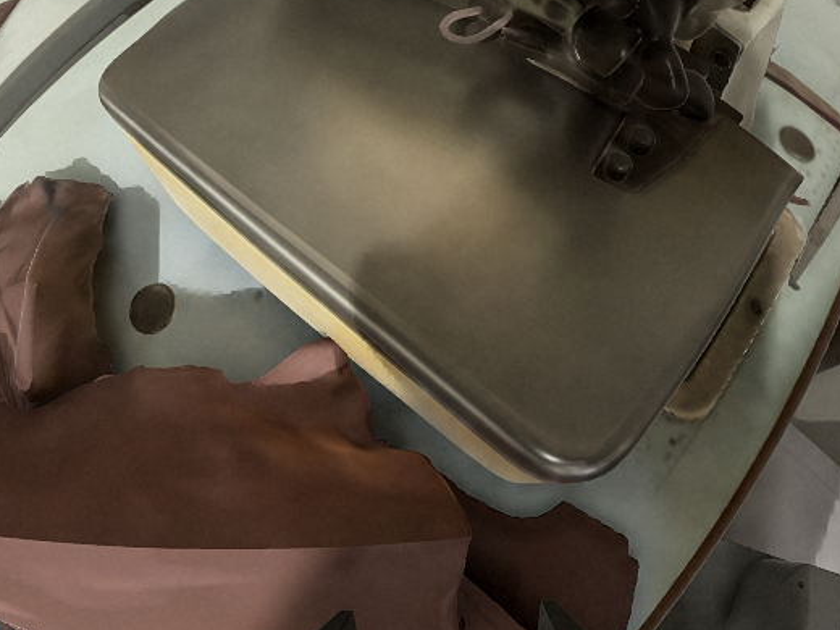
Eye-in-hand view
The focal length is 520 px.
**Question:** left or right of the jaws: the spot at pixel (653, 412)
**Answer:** For the spot at pixel (653, 412), it's right.

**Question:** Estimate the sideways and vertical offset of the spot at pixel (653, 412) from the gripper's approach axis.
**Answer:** The gripper should go 4 cm right and 5 cm up.

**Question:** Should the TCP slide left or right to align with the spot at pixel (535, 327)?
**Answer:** The answer is right.

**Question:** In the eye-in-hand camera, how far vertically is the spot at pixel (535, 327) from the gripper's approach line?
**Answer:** Target offset 6 cm up.

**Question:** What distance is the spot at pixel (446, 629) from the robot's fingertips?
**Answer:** Something like 3 cm.

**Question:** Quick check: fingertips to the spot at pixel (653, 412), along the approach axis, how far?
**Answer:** That'd be 1 cm.

